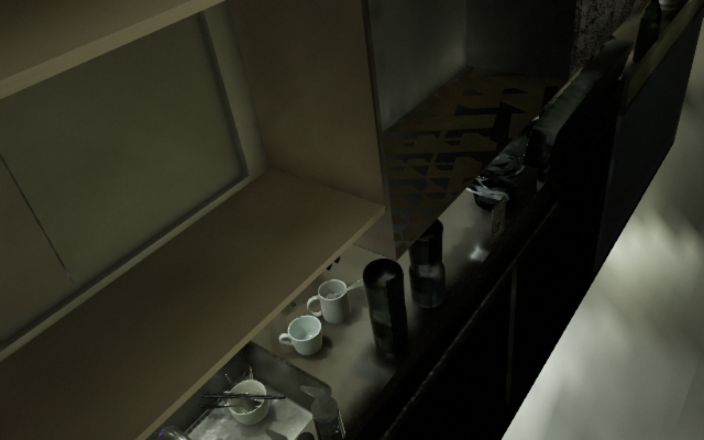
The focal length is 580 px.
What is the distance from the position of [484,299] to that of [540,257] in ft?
1.50

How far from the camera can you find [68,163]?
0.89m

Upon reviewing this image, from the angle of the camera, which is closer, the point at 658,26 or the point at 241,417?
the point at 241,417

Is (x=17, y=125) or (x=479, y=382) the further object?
(x=479, y=382)

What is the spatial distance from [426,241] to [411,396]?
38.2cm

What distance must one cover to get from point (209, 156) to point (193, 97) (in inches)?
4.77

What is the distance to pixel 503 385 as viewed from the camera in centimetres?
216.3

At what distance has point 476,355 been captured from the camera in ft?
5.88

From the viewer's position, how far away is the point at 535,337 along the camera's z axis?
2267mm

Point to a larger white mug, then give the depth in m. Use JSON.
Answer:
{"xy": [329, 307], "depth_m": 1.586}

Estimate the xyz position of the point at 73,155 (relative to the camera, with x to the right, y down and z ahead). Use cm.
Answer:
(-42.8, -9.9, 89.1)

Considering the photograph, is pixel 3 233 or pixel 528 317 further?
pixel 528 317

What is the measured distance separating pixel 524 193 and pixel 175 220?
4.266 feet

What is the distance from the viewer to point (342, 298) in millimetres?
1579

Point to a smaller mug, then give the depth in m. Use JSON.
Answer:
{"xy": [304, 333], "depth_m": 1.593}

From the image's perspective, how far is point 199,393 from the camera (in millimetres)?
1640

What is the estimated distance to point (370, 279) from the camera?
1376 mm

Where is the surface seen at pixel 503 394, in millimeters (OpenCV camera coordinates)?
(574, 661, 2201)

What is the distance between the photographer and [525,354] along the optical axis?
7.283 feet

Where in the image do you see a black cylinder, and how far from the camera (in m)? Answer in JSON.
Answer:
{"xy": [381, 283], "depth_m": 1.363}
